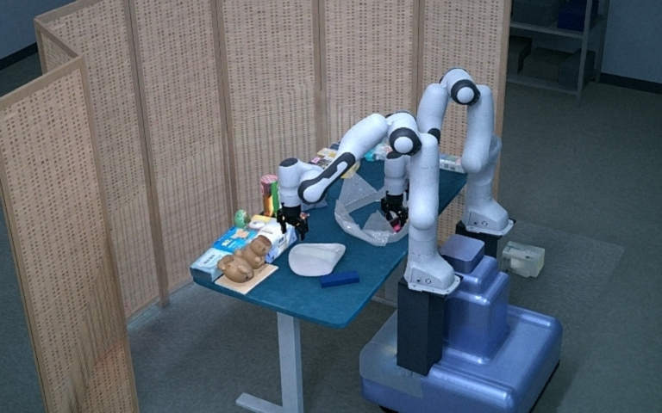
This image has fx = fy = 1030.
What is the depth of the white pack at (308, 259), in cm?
418.2
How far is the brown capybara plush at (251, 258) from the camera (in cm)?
419.9
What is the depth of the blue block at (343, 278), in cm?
412.0
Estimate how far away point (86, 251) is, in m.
4.026
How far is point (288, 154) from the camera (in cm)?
541.8
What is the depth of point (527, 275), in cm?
547.7
